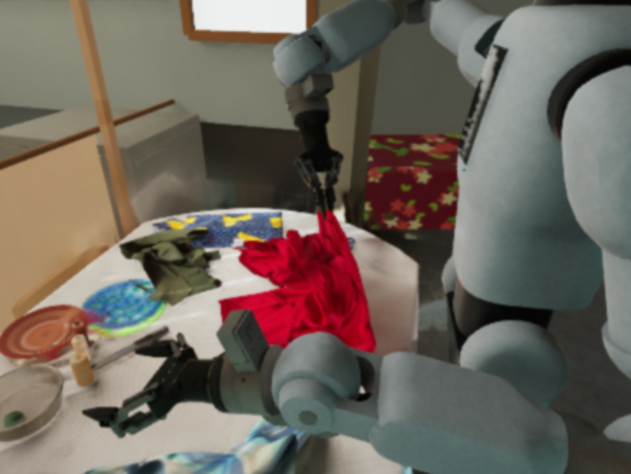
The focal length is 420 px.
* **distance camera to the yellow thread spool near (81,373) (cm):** 68.0
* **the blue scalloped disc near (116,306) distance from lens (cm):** 87.1
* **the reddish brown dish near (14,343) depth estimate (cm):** 76.9
